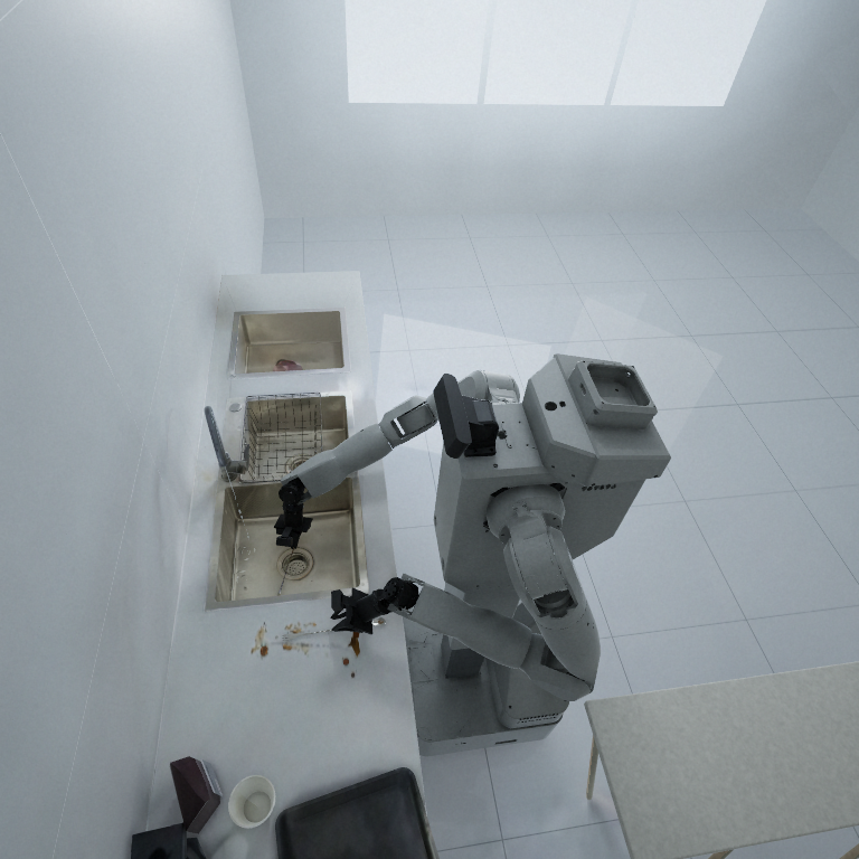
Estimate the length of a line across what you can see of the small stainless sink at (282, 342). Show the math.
True size ~ 44.2 cm
Edges: (230, 345), (348, 340)
Size in the image = sqrt((348 - 230)**2 + (345 - 340)**2) = 118 px
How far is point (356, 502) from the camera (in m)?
1.78
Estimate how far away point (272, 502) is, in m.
1.88
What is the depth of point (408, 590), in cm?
139.1
